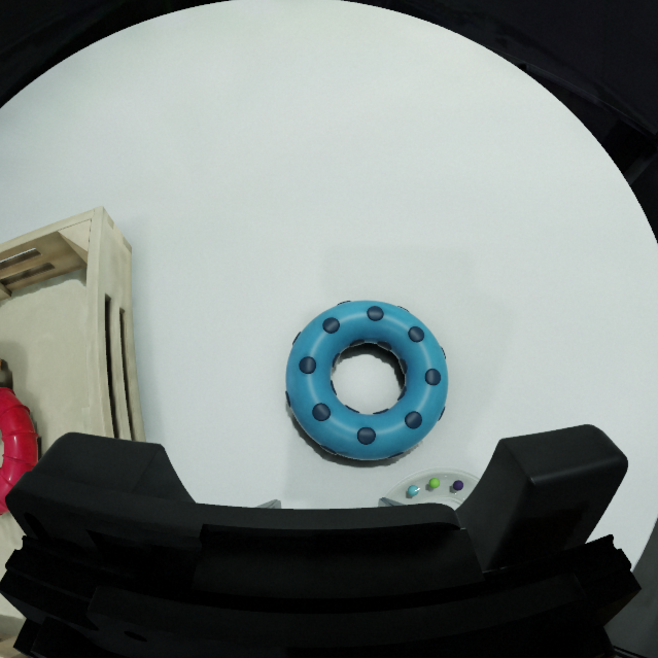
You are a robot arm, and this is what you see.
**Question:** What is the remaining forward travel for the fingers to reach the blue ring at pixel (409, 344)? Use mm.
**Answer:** 89

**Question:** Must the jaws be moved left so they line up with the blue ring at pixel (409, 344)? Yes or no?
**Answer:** No

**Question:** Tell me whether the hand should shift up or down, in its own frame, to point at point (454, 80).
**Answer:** up

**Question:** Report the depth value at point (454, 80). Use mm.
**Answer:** 382

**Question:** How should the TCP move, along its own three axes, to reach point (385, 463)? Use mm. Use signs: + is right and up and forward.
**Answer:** +34, -33, +61

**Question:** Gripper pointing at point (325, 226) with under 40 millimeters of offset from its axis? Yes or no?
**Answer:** No

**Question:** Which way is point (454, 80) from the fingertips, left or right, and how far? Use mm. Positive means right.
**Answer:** +153

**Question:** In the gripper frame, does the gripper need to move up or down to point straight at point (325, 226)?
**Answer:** up

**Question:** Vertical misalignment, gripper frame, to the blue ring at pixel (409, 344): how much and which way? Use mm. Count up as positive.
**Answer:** +34

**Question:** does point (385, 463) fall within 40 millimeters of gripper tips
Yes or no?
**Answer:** No

